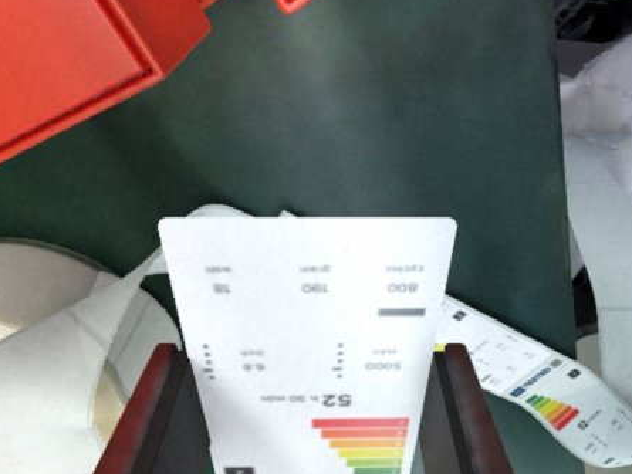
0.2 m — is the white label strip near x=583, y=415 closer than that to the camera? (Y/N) N.
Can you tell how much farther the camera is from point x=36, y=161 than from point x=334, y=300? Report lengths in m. Close to 0.150 m.
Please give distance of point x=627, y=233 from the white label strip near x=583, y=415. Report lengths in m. Around 0.128 m.
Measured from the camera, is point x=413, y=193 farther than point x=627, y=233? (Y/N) N.
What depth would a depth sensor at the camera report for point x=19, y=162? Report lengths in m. Point x=19, y=162 sits about 0.233 m away.
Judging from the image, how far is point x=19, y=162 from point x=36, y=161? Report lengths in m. The distance is about 0.008 m.
